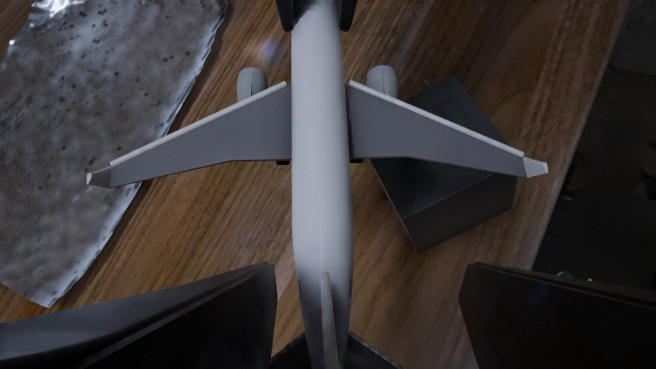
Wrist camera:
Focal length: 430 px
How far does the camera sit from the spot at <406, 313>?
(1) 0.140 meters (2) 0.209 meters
(2)
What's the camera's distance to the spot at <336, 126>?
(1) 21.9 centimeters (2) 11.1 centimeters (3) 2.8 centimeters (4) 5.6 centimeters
(2)
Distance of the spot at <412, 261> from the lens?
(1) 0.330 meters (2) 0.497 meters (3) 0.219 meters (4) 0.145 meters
(3)
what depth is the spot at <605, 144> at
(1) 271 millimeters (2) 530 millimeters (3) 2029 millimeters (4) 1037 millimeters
(4)
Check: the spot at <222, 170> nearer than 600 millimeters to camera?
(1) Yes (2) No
(1)
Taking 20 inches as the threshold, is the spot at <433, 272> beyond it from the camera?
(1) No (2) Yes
(1)
